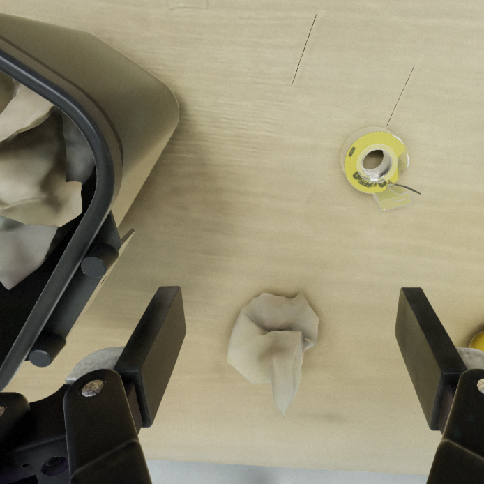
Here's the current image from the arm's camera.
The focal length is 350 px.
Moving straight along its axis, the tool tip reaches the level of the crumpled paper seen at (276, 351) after 14.0 cm.
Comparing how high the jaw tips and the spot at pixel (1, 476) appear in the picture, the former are higher.
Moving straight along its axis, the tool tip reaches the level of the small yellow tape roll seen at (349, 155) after 16.8 cm.
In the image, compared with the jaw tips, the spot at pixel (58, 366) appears lower.
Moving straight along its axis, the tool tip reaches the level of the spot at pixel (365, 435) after 19.2 cm.
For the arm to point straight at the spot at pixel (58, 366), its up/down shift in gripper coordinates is 23.5 cm down.
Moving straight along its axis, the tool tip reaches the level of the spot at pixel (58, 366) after 18.4 cm.
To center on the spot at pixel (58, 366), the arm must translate left.
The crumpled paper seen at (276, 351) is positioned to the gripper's left.
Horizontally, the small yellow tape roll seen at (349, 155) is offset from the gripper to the right.
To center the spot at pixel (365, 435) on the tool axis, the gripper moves 9.3 cm to the right and 35.8 cm down.
